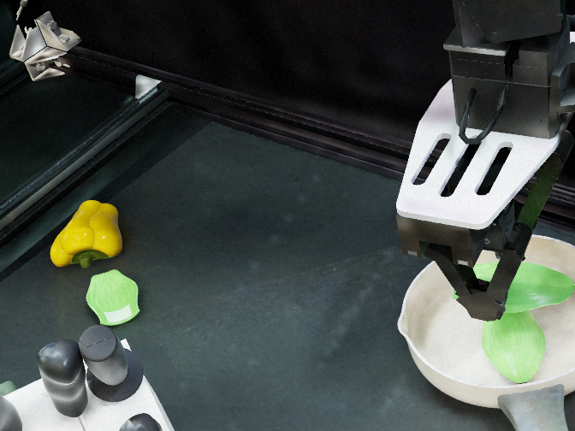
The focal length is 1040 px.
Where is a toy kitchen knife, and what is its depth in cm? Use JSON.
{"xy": [59, 379], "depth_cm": 39.5}
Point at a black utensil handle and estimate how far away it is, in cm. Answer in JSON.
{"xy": [109, 367], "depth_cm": 40.5}
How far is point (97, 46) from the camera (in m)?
0.912
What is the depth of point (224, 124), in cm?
81.4
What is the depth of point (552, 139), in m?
0.464
